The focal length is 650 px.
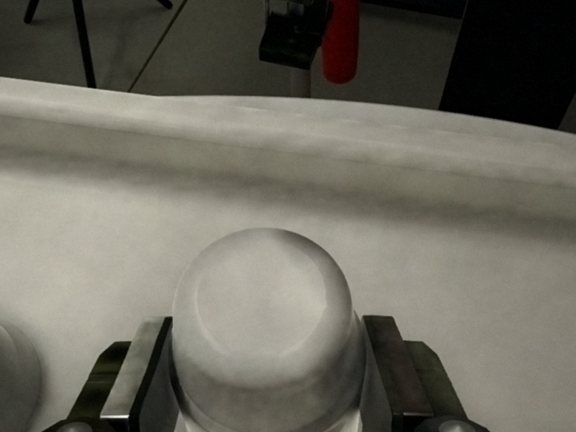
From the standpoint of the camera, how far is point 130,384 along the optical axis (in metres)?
0.108

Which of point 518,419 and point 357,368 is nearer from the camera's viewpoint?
point 357,368

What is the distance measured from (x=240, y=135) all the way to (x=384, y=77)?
1120 millimetres

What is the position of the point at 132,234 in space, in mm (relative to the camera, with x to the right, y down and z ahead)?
(-47, 6, 196)

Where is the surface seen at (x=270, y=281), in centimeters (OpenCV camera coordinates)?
(-0.3, 1.1, 10.7)

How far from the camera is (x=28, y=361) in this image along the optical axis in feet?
0.546

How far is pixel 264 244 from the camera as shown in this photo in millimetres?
111

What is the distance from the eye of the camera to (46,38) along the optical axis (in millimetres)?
1334

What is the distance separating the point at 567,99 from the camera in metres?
0.362

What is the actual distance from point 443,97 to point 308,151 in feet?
0.737

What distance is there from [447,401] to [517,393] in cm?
7.0

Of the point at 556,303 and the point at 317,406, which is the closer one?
the point at 317,406

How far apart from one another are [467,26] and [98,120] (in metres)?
0.225

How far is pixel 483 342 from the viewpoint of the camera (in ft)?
0.577

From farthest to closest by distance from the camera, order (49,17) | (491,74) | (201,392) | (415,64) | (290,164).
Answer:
(49,17)
(415,64)
(491,74)
(290,164)
(201,392)

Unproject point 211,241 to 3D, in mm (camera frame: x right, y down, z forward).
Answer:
(-23, 8, 195)

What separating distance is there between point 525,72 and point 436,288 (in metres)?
0.216

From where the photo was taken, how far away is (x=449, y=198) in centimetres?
19.2

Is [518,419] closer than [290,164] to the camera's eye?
Yes

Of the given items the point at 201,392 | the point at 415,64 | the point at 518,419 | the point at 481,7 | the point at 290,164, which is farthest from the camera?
the point at 415,64

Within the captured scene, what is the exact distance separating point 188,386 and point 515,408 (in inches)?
3.72

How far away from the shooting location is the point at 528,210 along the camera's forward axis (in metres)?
0.191

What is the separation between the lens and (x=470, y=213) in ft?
0.639
